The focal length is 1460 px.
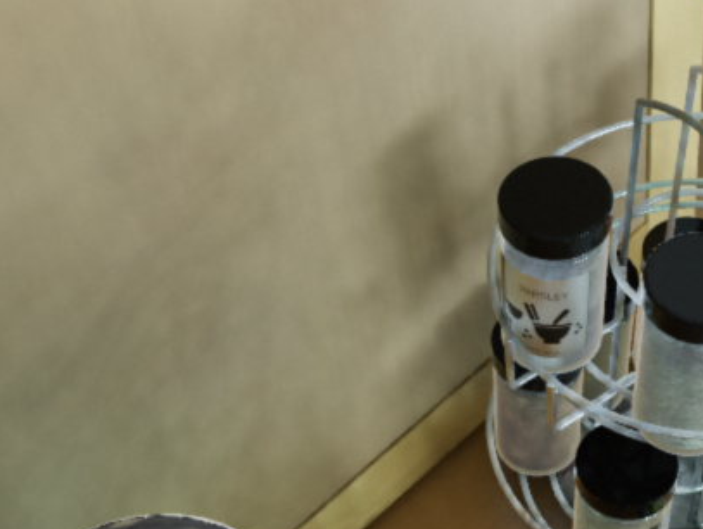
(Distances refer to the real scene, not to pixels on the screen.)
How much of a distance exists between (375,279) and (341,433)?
0.282 ft

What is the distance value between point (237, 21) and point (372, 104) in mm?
92

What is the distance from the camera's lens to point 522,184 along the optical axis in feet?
1.89

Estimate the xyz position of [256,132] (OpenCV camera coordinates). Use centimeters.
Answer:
(-3.5, -4.9, 54.6)

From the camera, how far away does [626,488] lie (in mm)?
630

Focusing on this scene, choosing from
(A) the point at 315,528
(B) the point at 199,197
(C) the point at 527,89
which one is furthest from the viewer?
(A) the point at 315,528

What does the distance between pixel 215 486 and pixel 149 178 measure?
0.18 m

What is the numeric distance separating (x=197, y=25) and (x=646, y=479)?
0.28 metres

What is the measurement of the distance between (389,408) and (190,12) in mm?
277

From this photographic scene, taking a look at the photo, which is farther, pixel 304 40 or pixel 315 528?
pixel 315 528

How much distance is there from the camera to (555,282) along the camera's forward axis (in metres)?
0.58

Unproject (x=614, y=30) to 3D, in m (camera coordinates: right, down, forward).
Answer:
(0.122, -0.109, 0.690)

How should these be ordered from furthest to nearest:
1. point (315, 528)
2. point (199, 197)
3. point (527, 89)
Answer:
point (315, 528) > point (527, 89) > point (199, 197)

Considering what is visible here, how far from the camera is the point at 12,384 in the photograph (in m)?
0.52

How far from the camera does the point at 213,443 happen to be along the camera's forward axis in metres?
0.62

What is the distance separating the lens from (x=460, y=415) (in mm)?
760

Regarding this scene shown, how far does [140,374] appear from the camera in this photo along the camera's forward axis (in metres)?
0.56

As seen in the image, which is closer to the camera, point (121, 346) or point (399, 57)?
point (121, 346)

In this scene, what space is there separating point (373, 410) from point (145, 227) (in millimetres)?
211

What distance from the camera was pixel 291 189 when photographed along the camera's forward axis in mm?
576

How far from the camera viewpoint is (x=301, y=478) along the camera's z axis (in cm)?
68.4

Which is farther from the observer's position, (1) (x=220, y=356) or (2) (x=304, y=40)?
(1) (x=220, y=356)

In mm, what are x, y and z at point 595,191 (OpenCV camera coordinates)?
(94, -28, 569)
